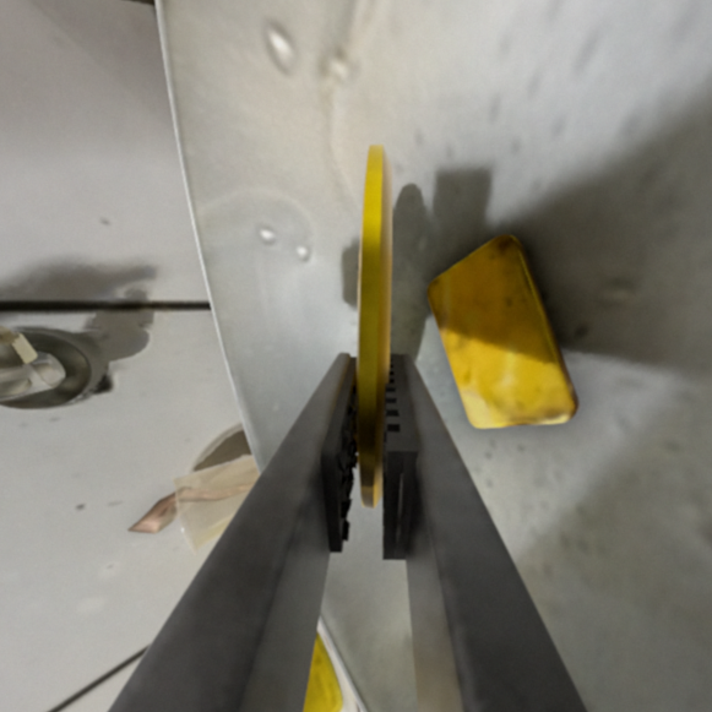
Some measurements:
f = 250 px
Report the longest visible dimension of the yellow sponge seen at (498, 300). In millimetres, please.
100 mm
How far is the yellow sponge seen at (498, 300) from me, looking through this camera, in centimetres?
13.4 cm
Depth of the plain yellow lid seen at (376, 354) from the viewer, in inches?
1.8 in
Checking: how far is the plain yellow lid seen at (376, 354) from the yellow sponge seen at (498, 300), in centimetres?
11.5 cm
